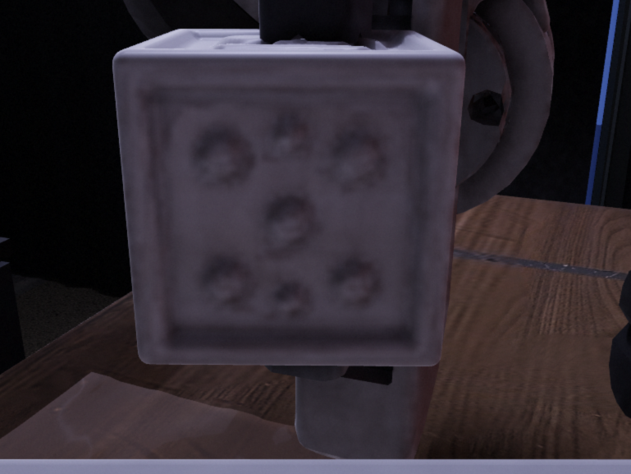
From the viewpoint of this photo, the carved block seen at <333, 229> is twelve centimetres away.
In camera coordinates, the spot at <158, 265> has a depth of twelve centimetres.
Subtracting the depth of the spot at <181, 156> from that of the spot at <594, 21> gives one hundred sixty-five centimetres.
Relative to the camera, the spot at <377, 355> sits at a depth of twelve centimetres.
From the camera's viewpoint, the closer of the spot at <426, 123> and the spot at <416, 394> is the spot at <426, 123>.
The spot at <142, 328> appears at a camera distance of twelve centimetres.
